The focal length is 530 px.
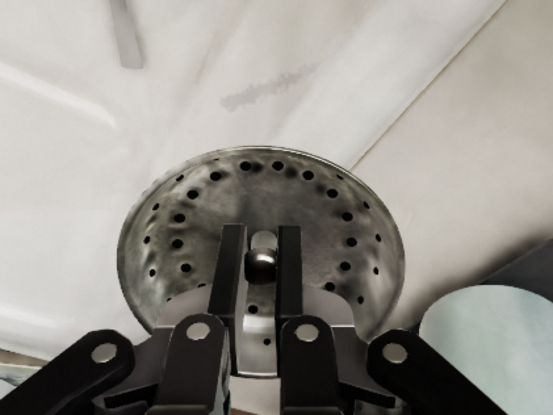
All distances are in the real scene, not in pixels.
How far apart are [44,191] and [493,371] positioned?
0.335 meters

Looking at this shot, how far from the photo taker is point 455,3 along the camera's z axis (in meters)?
0.191

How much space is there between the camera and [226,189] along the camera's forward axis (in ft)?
0.514

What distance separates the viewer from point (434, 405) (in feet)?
0.338

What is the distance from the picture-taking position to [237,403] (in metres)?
0.474

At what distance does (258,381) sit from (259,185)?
0.322 meters

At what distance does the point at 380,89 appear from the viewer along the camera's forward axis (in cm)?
21.9

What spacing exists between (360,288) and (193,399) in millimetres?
77

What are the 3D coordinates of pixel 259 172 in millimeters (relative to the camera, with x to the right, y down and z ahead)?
(-5, -11, 153)

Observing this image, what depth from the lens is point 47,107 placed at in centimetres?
44.9

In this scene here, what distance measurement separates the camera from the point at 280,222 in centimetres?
16.2

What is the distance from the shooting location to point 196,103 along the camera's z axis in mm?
397

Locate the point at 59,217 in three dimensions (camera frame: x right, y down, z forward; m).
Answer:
(-0.164, 0.005, 0.407)

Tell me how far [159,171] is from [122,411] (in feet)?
1.059

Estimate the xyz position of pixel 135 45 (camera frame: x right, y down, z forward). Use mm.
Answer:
(-114, -133, 420)

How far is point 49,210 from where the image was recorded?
0.405 metres
